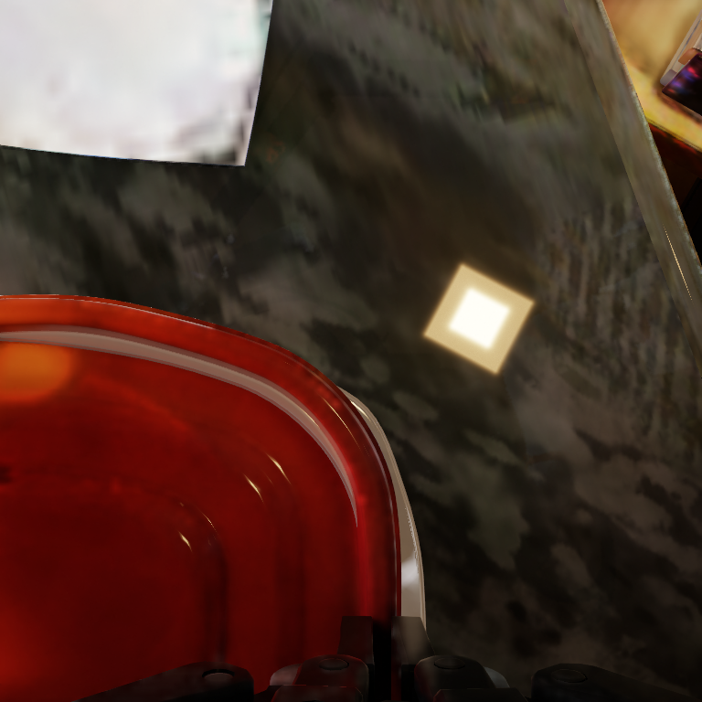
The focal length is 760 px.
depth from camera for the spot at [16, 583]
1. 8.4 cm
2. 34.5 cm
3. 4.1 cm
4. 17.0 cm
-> 4
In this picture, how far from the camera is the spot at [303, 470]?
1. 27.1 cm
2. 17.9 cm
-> 2
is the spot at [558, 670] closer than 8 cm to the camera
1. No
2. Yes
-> 1
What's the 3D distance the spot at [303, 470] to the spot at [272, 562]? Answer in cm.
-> 2.2 cm
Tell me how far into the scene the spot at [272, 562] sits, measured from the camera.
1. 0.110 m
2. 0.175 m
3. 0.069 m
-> 2
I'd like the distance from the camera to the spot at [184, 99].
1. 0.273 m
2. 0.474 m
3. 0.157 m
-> 1
